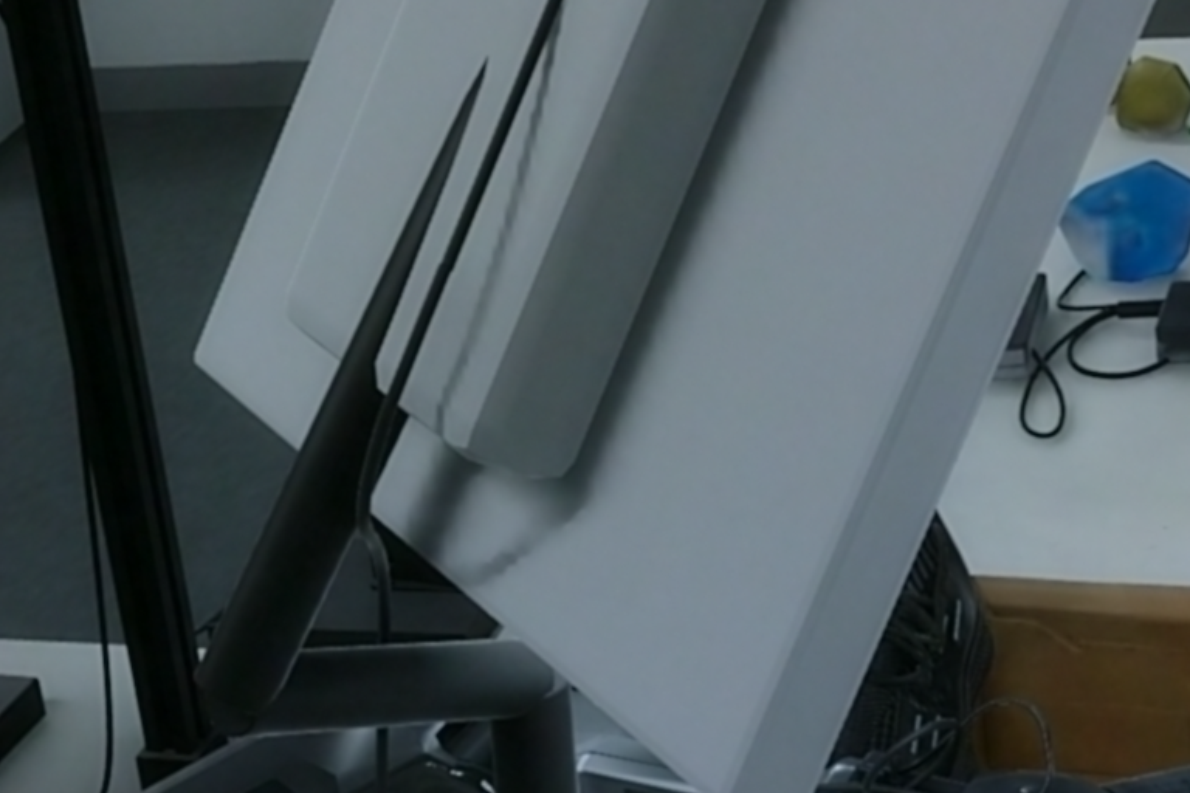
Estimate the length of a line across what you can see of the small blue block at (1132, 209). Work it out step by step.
Real size ≈ 8.6 cm
Edges: (1118, 172), (1159, 275)
Apparent size = √((1159 - 1118)² + (275 - 172)²) = 111 px
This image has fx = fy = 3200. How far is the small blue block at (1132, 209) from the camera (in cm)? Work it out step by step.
Distance = focal length · real size / apparent size = 3200 · 8.6 / 111 = 247.9 cm
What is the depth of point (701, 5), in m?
0.751
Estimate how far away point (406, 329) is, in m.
0.795
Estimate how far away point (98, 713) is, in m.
2.089
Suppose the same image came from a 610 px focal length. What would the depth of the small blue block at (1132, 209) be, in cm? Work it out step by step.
Distance = focal length · real size / apparent size = 610 · 8.6 / 111 = 47.3 cm
